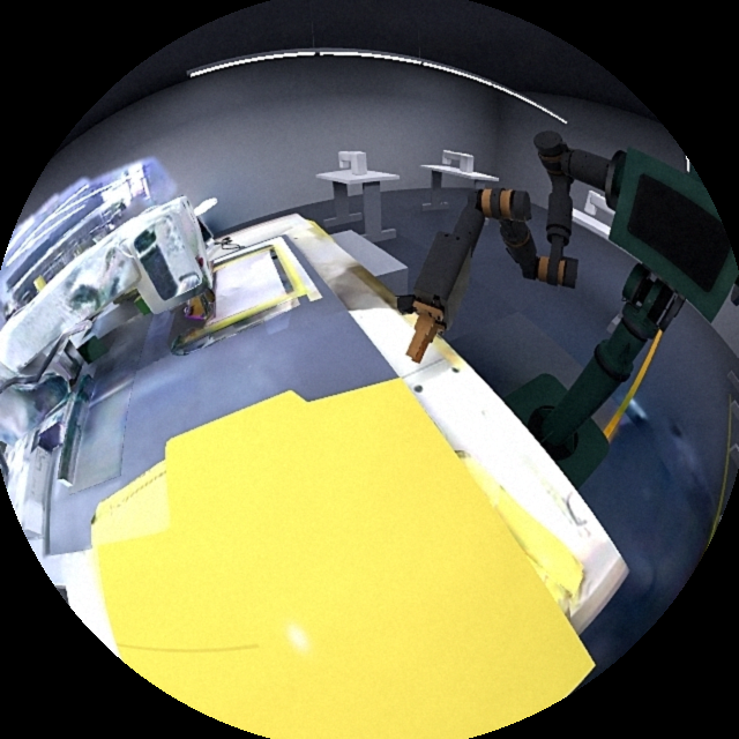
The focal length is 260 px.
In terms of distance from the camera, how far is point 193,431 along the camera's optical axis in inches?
11.93

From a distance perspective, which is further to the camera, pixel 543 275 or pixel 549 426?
pixel 549 426

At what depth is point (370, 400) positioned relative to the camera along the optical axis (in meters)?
0.328

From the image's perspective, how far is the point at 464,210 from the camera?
13.43 inches

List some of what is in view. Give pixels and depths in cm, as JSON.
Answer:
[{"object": "white sewing machine", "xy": [169, 275], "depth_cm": 31.4}]

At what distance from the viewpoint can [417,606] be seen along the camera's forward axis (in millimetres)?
169

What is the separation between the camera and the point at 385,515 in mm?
234

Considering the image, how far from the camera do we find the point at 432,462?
0.883 ft

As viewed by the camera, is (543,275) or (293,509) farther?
(543,275)

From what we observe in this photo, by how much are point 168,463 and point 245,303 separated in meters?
0.403

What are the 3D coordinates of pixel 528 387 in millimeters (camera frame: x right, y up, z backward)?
(701, -79, -1018)

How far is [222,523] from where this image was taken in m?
0.224

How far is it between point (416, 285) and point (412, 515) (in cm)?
25.3

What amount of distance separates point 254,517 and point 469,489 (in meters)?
0.231

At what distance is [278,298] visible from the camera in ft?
1.816

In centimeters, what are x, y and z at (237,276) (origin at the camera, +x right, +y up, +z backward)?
(-37.9, 26.6, -65.8)

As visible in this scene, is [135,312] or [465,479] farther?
[135,312]

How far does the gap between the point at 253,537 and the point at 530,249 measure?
0.644 meters
